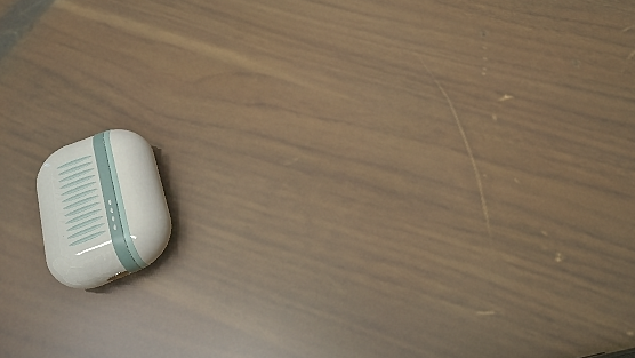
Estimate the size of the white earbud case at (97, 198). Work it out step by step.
Actual span ≈ 5.8 cm
Edges: (82, 139), (118, 278)
Span in pixels = √((118 − 82)² + (278 − 139)²) = 144 px
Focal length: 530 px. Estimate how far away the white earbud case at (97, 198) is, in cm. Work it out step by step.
Depth = focal length × actual span ÷ span in pixels = 530 × 5.8 ÷ 144 = 21.3 cm
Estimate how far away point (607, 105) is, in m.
0.238
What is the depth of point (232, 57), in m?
0.258
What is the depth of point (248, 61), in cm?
25.7
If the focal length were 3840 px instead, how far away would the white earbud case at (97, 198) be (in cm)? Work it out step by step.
Depth = focal length × actual span ÷ span in pixels = 3840 × 5.8 ÷ 144 = 154.7 cm
